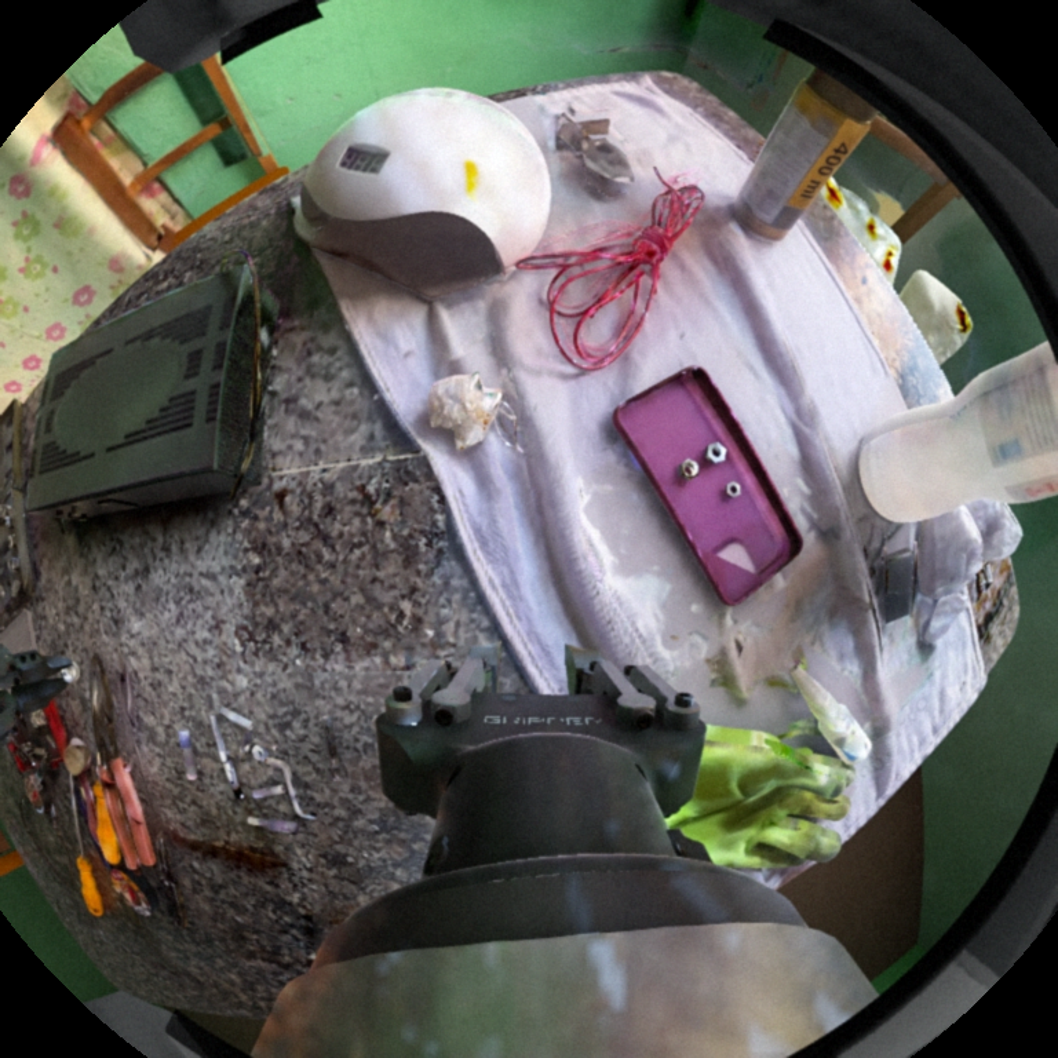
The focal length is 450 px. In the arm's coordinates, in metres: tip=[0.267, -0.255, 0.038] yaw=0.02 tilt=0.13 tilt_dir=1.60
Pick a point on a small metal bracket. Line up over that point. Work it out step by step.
Small metal bracket: pixel (612, 166)
Going straight down, the gripper lands at: (529, 632)
Error right in the picture: about 0.059 m
Error up in the picture: about 0.390 m
Picture right, in the arm's axes = (cos(yaw), sin(yaw)) = (cos(0.02), sin(0.02)) = (1.000, 0.020)
Picture up, in the arm's axes = (-sin(yaw), cos(yaw)) = (-0.020, 1.000)
Move = error right * picture right + error up * picture up = 0.059 * (1.000, 0.020) + 0.390 * (-0.020, 1.000) = (0.051, 0.391) m
New position = tip + move = (0.267, -0.255) + (0.051, 0.391) = (0.318, 0.136) m
Length of the move = sqrt(0.051^2 + 0.391^2) = 0.394 m
Lined up before the move (within 0.02 m)? 0.394 >= 0.02, so no
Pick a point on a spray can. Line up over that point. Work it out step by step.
Spray can: pixel (794, 167)
Going straight down, the gripper lands at: (529, 632)
Error right in the picture: about 0.192 m
Error up in the picture: about 0.349 m
Picture right, in the arm's axes = (cos(yaw), sin(yaw)) = (cos(0.02), sin(0.02)) = (1.000, 0.020)
Picture up, in the arm's axes = (-sin(yaw), cos(yaw)) = (-0.020, 1.000)
Move = error right * picture right + error up * picture up = 0.192 * (1.000, 0.020) + 0.349 * (-0.020, 1.000) = (0.185, 0.353) m
New position = tip + move = (0.267, -0.255) + (0.185, 0.353) = (0.452, 0.098) m
Length of the move = sqrt(0.185^2 + 0.353^2) = 0.399 m
Lined up before the move (within 0.02 m)? 0.399 >= 0.02, so no
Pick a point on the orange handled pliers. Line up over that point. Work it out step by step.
Orange handled pliers: pixel (117, 772)
Going straight down, the gripper lands at: (529, 632)
Error right in the picture: about -0.370 m
Error up in the picture: about -0.173 m
Picture right, in the arm's axes = (cos(yaw), sin(yaw)) = (cos(0.02), sin(0.02)) = (1.000, 0.020)
Picture up, in the arm's axes = (-sin(yaw), cos(yaw)) = (-0.020, 1.000)
Move = error right * picture right + error up * picture up = -0.370 * (1.000, 0.020) + (-0.173) * (-0.020, 1.000) = (-0.367, -0.180) m
New position = tip + move = (0.267, -0.255) + (-0.367, -0.180) = (-0.100, -0.435) m
Length of the move = sqrt((-0.367)^2 + (-0.180)^2) = 0.409 m
Lined up before the move (within 0.02 m)? 0.409 >= 0.02, so no
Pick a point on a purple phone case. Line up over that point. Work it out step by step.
Purple phone case: pixel (723, 526)
Going straight down, the gripper lands at: (529, 632)
Error right in the picture: about 0.131 m
Error up in the picture: about 0.072 m
Picture right, in the arm's axes = (cos(yaw), sin(yaw)) = (cos(0.02), sin(0.02)) = (1.000, 0.020)
Picture up, in the arm's axes = (-sin(yaw), cos(yaw)) = (-0.020, 1.000)
Move = error right * picture right + error up * picture up = 0.131 * (1.000, 0.020) + 0.072 * (-0.020, 1.000) = (0.130, 0.075) m
New position = tip + move = (0.267, -0.255) + (0.130, 0.075) = (0.397, -0.180) m
Length of the move = sqrt(0.130^2 + 0.075^2) = 0.150 m
Lined up before the move (within 0.02 m)? 0.150 >= 0.02, so no
